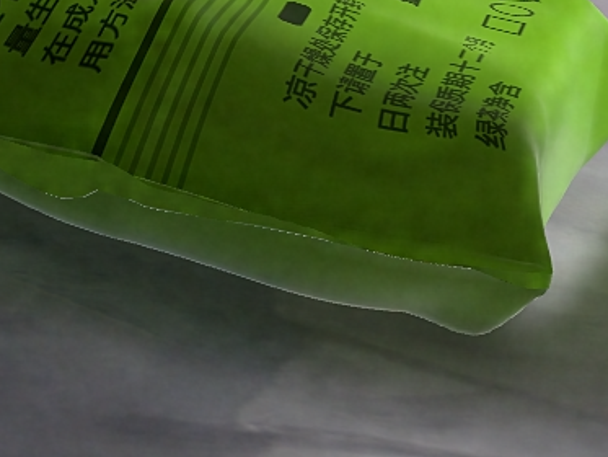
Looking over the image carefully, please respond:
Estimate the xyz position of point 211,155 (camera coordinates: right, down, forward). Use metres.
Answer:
(-0.010, -0.008, 0.549)

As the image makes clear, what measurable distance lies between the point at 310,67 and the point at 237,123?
0.049 ft

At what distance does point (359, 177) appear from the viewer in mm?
548

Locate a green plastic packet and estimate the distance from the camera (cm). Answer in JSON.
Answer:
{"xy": [233, 22], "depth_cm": 56.6}

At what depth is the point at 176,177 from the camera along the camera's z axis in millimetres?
547

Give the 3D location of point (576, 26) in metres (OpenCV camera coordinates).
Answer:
(0.034, -0.025, 0.609)

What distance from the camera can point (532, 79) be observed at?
577 millimetres

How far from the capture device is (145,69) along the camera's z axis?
0.554 meters

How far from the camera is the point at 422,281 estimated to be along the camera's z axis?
54.9cm

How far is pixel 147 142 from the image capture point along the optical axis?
54.9 cm

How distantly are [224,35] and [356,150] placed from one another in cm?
2.3

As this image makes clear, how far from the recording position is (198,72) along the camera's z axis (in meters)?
0.555

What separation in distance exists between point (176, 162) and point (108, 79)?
1.4 centimetres

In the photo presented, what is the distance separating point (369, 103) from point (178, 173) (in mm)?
25

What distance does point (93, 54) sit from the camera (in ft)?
1.826
